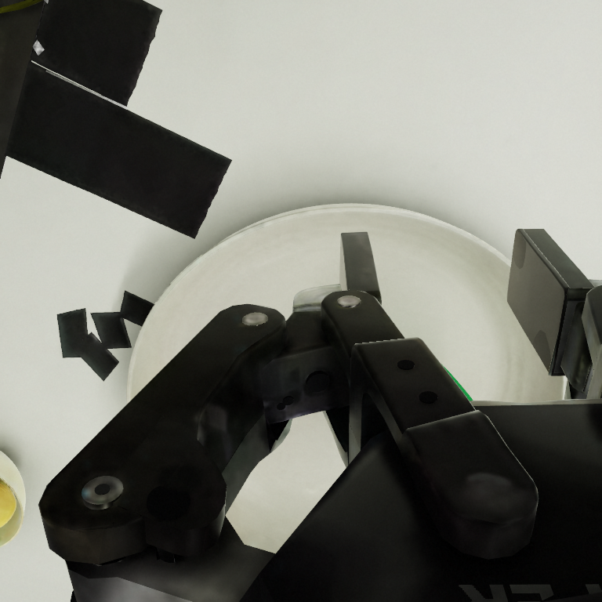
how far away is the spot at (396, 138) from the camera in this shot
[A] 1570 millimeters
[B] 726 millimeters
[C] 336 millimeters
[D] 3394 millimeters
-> C
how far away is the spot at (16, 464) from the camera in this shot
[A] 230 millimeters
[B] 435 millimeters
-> B
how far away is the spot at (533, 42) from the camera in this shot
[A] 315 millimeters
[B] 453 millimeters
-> A
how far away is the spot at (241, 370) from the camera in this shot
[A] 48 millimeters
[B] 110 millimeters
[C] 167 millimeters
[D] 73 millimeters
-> B
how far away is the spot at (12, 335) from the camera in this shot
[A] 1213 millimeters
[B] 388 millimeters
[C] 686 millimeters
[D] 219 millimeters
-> B
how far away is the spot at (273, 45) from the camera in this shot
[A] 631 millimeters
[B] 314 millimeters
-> B
